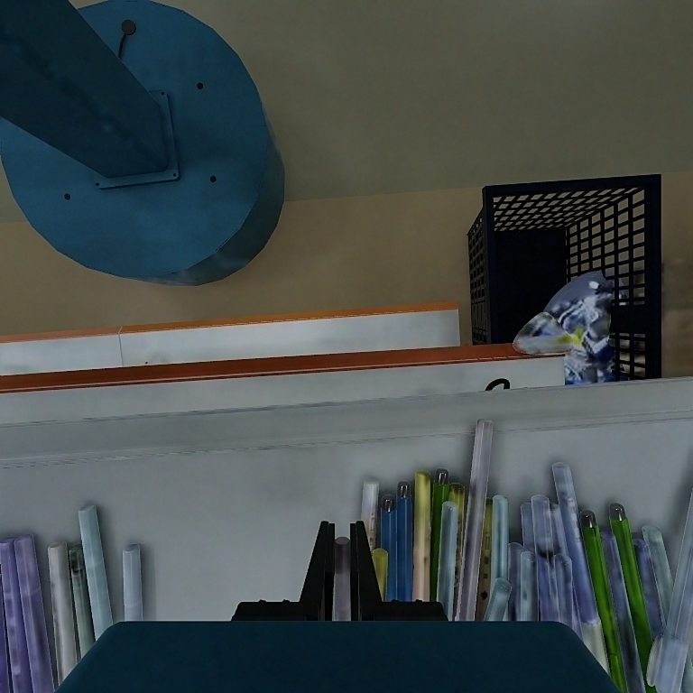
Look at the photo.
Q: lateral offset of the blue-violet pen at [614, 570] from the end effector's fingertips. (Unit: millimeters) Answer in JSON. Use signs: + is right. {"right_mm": 159}
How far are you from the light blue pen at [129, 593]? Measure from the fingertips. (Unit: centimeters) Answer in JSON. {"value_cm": 13.5}
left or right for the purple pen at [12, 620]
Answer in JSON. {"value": "left"}
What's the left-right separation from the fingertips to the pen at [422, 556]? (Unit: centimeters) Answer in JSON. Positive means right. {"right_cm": 4.6}
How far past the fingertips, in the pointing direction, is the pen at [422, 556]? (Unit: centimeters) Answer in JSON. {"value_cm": 2.1}
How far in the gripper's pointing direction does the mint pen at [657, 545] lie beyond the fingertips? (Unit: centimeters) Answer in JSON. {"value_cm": 2.4}
